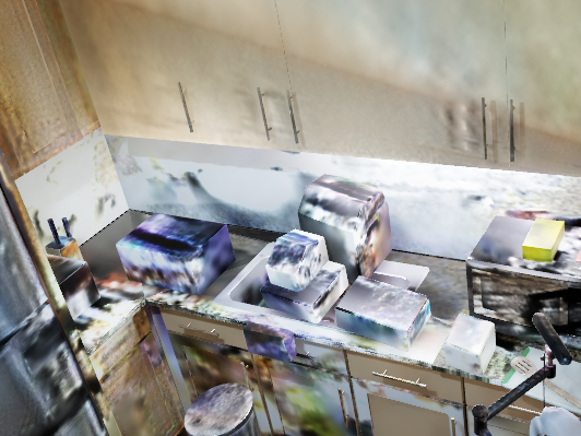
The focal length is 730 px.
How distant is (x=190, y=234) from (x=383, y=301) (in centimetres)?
92.0

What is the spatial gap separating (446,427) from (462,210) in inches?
31.47

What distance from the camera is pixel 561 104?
2018 mm

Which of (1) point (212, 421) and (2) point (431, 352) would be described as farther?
(1) point (212, 421)

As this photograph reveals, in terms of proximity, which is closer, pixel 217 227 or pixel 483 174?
pixel 483 174

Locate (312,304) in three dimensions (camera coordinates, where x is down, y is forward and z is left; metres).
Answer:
(0.307, 2.584, -0.080)

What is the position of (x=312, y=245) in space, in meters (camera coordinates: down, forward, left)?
(0.101, 2.688, -0.083)

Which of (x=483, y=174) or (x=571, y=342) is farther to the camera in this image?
(x=483, y=174)

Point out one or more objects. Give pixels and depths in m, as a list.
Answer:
- rectangular box [197,264]: 2.927 m
- microwave [530,286]: 2.258 m
- yellow box [552,231]: 2.315 m
- white container [465,341]: 2.293 m

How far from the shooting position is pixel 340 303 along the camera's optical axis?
257.4 centimetres

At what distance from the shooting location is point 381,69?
7.403 feet

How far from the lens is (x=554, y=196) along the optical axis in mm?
2509

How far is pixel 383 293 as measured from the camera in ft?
8.454

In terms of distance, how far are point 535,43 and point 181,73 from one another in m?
1.295

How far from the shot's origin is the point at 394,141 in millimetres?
2369

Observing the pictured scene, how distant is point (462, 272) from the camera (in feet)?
9.131

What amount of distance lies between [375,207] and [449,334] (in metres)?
0.627

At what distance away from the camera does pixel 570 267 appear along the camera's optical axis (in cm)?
222.4
